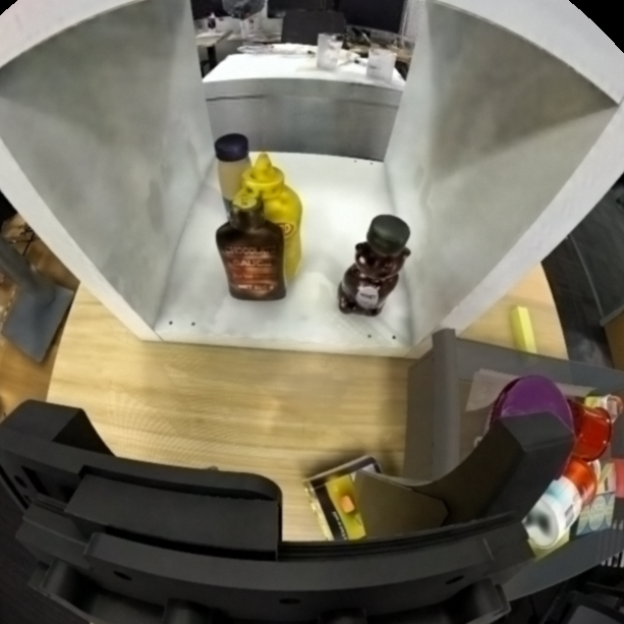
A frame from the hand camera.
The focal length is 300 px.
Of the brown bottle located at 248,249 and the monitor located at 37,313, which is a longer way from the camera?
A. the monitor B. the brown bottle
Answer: A. the monitor
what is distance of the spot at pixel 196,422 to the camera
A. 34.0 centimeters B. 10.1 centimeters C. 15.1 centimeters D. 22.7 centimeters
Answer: A. 34.0 centimeters
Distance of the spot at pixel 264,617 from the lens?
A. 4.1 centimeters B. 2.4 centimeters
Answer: B. 2.4 centimeters
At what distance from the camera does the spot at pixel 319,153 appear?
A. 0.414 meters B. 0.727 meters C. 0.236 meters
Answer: B. 0.727 meters
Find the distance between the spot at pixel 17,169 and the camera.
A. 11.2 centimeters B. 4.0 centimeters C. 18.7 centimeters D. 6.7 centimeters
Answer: A. 11.2 centimeters
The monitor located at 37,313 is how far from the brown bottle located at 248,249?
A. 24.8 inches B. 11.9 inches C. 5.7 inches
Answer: A. 24.8 inches
